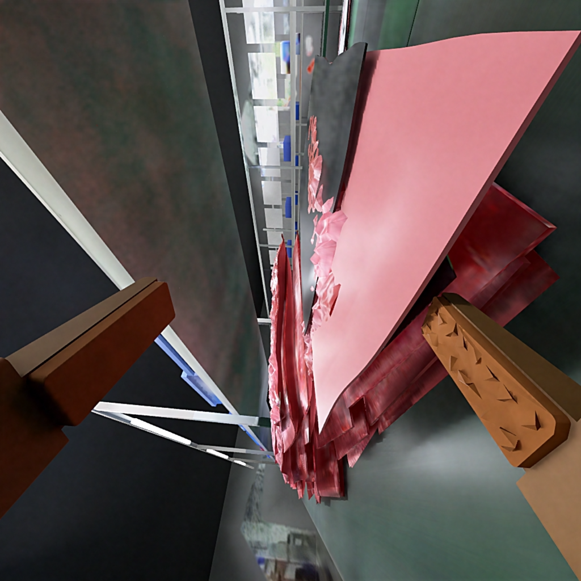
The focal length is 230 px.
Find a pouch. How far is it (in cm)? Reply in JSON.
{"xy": [288, 370], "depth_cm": 26.5}
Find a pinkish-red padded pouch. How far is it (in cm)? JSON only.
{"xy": [325, 297], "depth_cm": 14.2}
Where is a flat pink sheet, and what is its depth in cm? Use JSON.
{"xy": [472, 88], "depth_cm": 4.1}
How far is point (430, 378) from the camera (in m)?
0.131
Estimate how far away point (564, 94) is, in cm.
7.0
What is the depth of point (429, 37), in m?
0.157
